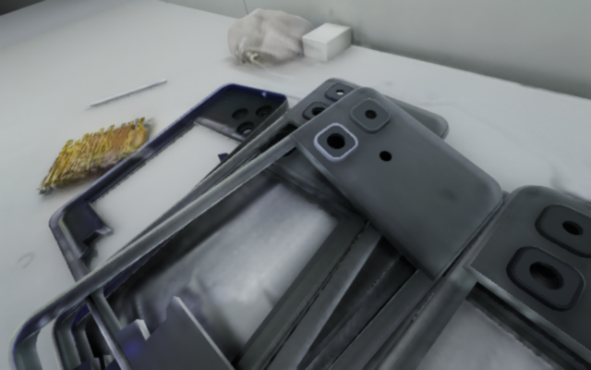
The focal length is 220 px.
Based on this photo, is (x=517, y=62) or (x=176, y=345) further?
(x=517, y=62)

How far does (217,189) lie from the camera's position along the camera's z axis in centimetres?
9.2

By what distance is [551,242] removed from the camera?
7.7cm

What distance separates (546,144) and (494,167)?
0.034m

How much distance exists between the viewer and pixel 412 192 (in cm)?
8.9

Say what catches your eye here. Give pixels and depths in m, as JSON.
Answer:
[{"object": "small white box", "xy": [324, 44], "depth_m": 0.215}]

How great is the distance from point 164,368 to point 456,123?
0.193 meters

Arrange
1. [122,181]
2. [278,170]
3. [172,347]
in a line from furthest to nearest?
[122,181] → [278,170] → [172,347]

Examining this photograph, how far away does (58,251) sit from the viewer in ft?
0.465

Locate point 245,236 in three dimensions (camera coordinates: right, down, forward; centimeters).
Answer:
(-2.8, 2.9, 12.3)

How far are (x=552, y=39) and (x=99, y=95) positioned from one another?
43.7 cm

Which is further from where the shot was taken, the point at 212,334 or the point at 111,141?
the point at 111,141

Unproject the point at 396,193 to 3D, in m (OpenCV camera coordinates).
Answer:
(0.041, 0.004, 0.089)

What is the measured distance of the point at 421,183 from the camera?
91 mm

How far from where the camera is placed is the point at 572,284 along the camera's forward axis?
6.8 cm

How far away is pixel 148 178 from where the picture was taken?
6.61 inches

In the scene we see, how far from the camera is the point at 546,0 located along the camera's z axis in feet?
0.415
